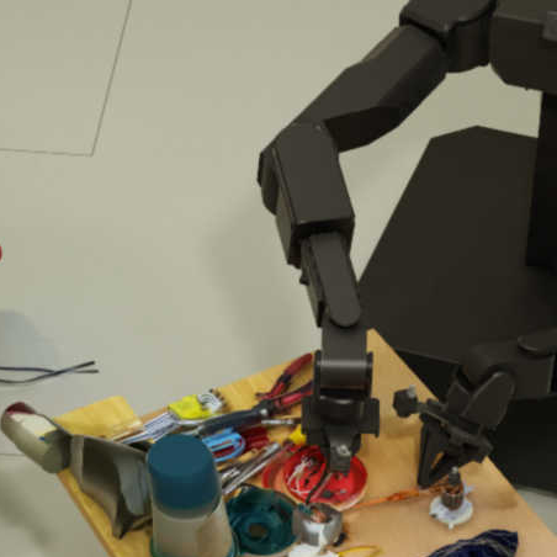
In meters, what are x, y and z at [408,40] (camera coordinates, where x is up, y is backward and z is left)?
(0.332, -3.539, -0.181)

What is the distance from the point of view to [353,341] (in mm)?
3244

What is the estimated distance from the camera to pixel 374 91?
11.410ft

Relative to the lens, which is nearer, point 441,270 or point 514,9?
point 514,9

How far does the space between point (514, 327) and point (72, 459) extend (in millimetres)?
790

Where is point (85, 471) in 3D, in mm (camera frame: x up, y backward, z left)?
(-252, -3313, 252)

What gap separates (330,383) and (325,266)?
0.527ft

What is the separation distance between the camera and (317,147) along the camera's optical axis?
3386 millimetres

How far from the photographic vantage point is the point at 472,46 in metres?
3.587

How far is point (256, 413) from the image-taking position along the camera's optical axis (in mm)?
3445

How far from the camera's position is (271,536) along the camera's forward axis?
3.302 metres

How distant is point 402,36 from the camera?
11.621 feet

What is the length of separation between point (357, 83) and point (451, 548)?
669 mm

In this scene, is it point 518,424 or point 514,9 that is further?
point 518,424

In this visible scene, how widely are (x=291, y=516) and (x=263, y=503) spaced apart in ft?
0.141

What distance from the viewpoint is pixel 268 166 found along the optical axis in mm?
3390

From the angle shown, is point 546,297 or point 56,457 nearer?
point 56,457

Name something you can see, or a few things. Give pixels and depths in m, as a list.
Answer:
- red black pliers [270, 401]: 3.514 m
